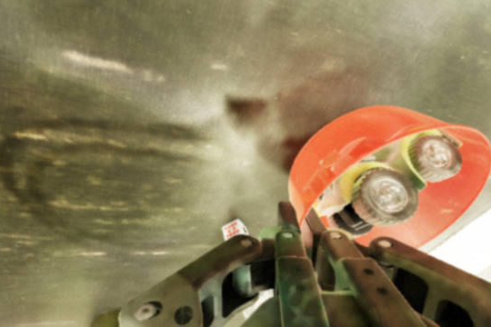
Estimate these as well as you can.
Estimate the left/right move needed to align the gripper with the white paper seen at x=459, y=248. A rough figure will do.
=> Around 25 centimeters right.
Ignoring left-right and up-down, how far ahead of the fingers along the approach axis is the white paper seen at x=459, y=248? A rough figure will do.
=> Approximately 18 centimeters.
